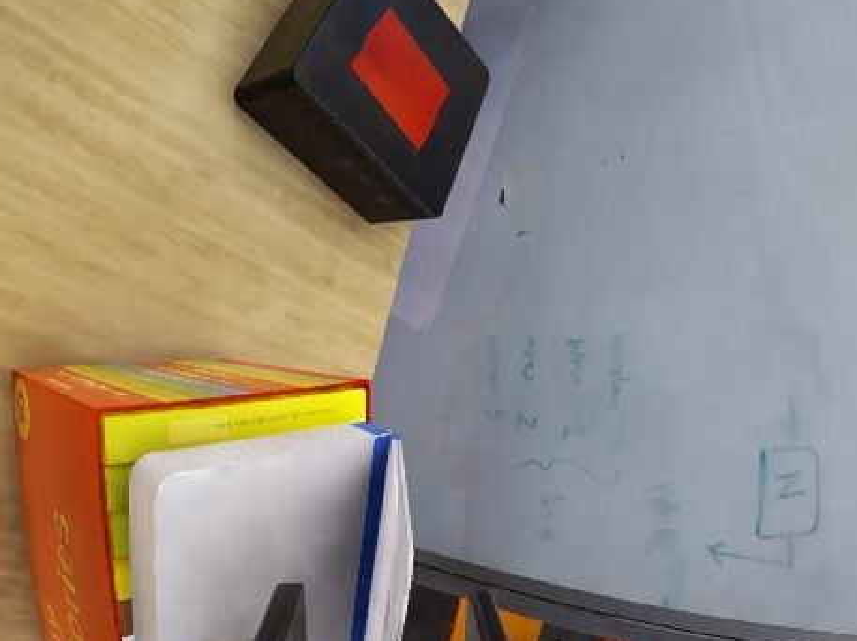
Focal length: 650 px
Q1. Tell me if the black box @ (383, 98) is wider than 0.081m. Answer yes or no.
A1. yes

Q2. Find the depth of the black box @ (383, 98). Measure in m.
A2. around 0.306m

